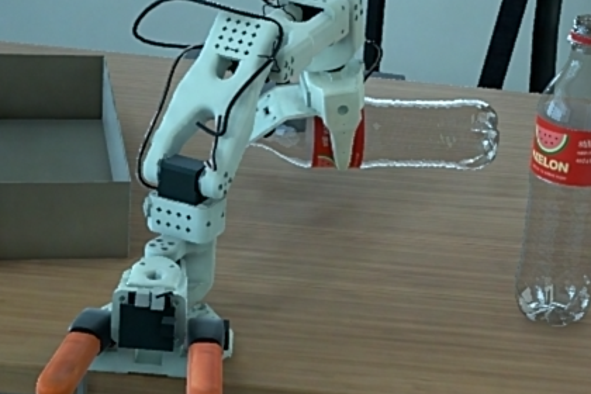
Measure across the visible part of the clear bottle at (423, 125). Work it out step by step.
Actual span: about 5.9 cm
Edge pixels: (423, 167), (424, 101)
Span in the image = sqrt((424 - 423)^2 + (167 - 101)^2) = 66 px
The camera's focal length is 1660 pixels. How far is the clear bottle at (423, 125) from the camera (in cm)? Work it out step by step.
Distance = focal length * actual span / span in the image = 1660 * 5.9 / 66 = 148.4 cm
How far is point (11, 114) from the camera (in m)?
1.593
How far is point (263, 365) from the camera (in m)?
1.208
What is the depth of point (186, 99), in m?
1.228
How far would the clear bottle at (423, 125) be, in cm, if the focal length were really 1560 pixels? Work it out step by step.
Distance = focal length * actual span / span in the image = 1560 * 5.9 / 66 = 139.5 cm
